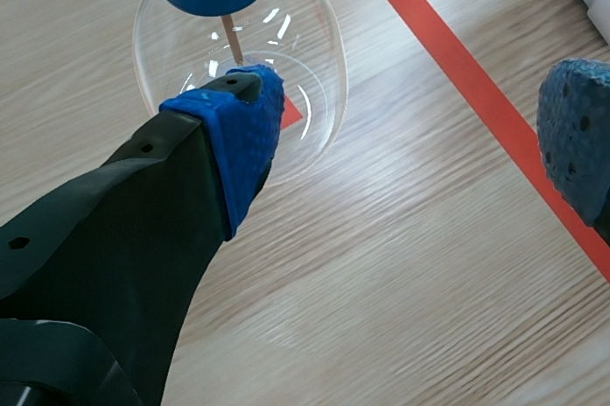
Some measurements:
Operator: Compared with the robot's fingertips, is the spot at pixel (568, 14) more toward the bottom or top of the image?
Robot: top
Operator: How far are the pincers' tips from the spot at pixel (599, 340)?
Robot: around 19.4 cm
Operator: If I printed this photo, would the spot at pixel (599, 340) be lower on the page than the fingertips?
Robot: yes
